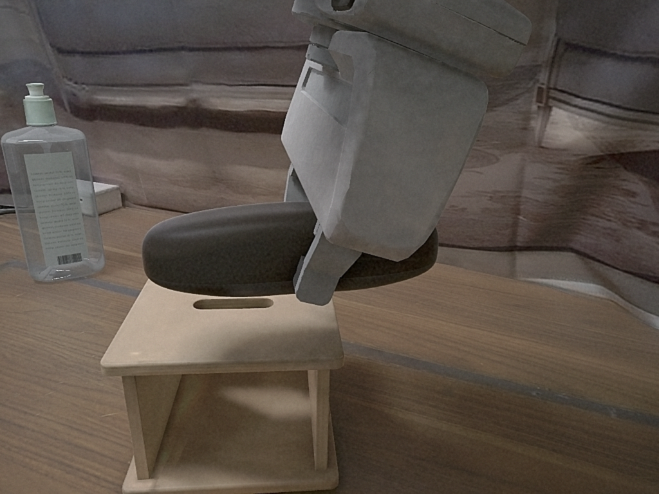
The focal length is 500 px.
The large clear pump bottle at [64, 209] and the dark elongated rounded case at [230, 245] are 47 cm apart.
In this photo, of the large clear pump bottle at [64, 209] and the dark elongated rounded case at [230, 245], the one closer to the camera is the dark elongated rounded case.
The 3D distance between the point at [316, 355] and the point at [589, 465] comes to 24 cm.
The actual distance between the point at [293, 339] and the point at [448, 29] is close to 22 cm.
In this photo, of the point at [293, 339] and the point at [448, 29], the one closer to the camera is the point at [448, 29].
